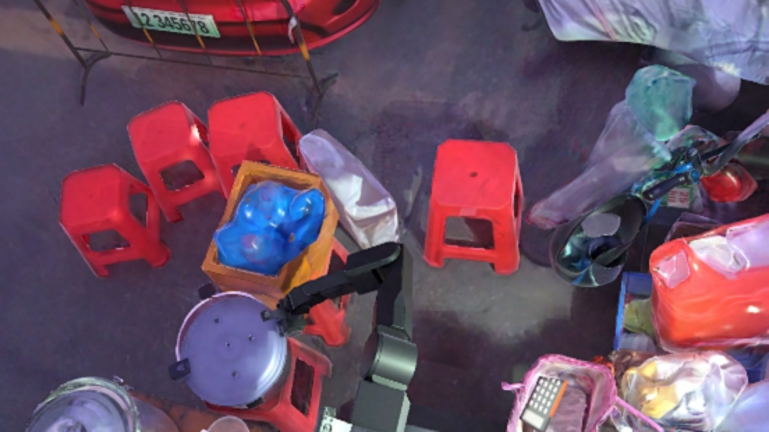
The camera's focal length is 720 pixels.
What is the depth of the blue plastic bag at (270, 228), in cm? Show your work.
Physical size ≈ 30.9 cm
Endpoints: (229, 220), (317, 237)
Apparent size = √((317 - 229)² + (237 - 220)²) = 90 px
Depth = focal length · physical size / apparent size = 720 · 30.9 / 90 = 247.2 cm
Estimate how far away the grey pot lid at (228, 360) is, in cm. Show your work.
Physical size ≈ 35.3 cm
Endpoints: (204, 399), (264, 303)
Apparent size = √((264 - 204)² + (399 - 303)²) = 113 px
Depth = focal length · physical size / apparent size = 720 · 35.3 / 113 = 224.9 cm
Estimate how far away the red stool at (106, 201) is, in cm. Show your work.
Physical size ≈ 46.3 cm
Endpoints: (98, 165), (120, 263)
Apparent size = √((120 - 98)² + (263 - 165)²) = 100 px
Depth = focal length · physical size / apparent size = 720 · 46.3 / 100 = 333.4 cm
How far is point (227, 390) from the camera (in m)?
2.239
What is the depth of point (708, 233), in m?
2.057
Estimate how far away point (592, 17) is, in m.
2.971
